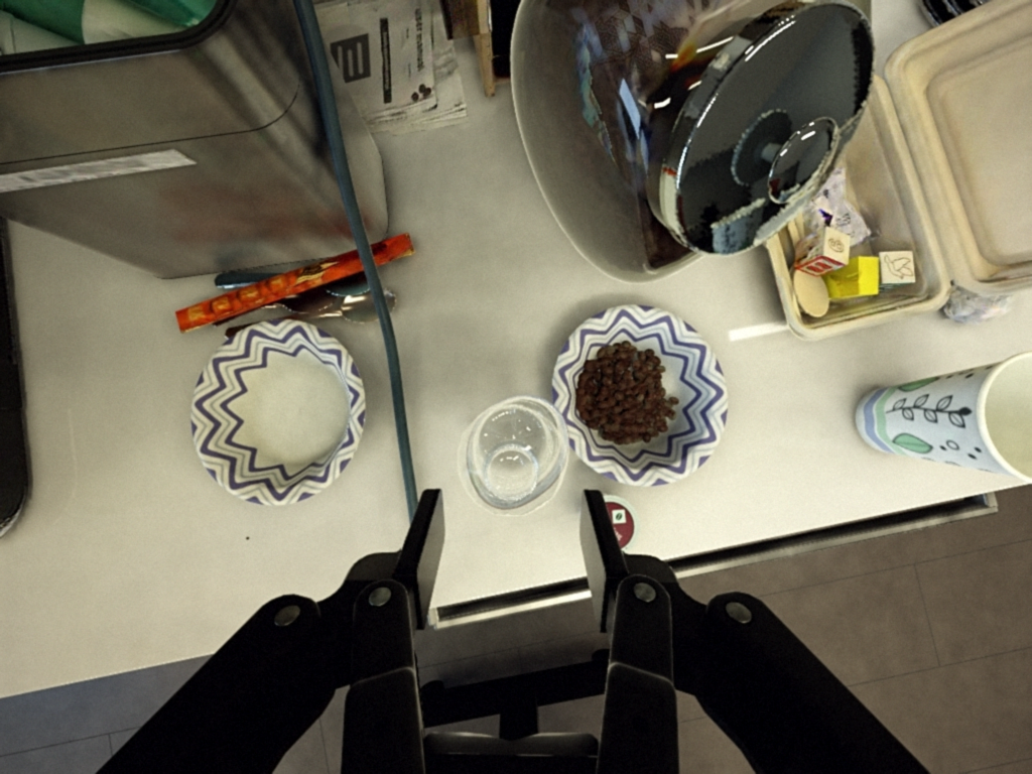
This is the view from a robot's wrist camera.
width of the clear plastic water bottle at (494, 453) in scene:
2.4 inches
point-to-point distance the clear plastic water bottle at (494, 453)–the white patterned paper cup at (957, 417):
13.0 inches
sensor-to-red letter block at (826, 244) distance:
13.1 inches
